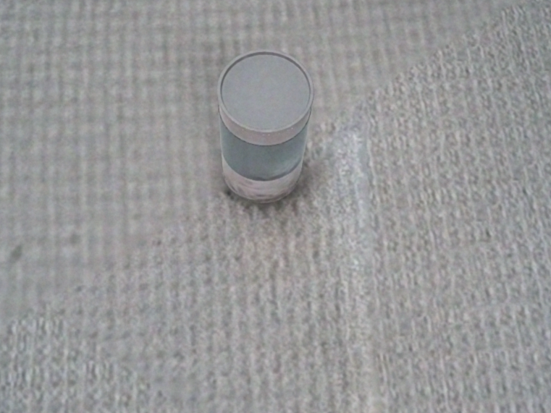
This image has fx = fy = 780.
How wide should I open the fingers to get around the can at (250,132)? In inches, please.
1.6
